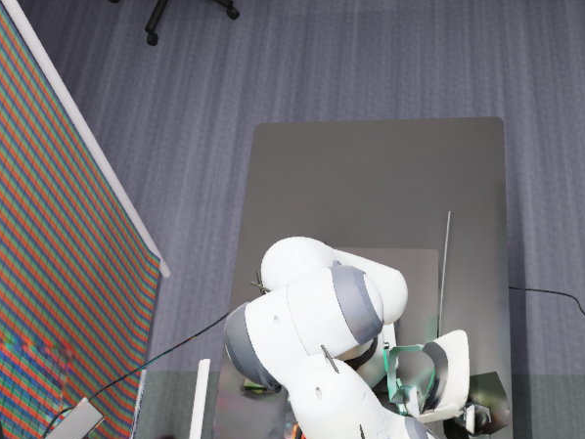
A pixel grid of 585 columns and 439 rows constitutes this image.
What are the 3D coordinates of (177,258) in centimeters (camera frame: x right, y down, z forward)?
(-41.3, 14.1, 301.0)

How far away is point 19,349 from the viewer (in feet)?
6.34

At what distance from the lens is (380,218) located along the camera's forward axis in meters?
1.96

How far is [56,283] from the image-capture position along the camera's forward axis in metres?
2.13

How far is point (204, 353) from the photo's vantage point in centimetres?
278.2

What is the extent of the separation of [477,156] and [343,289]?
1.06 m

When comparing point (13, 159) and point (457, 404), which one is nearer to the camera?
point (457, 404)

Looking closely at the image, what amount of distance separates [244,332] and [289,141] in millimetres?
1107

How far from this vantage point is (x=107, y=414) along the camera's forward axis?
7.891ft

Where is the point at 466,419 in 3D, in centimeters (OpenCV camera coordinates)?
(33.1, 38.2, 157.3)

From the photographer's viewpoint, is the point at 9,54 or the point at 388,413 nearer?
the point at 388,413

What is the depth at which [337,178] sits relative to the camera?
2.04 metres

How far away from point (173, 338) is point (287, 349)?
5.972 feet

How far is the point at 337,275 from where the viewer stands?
108.1cm

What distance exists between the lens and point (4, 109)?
191.8 centimetres

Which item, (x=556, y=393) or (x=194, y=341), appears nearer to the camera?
(x=556, y=393)

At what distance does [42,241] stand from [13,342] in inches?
10.96
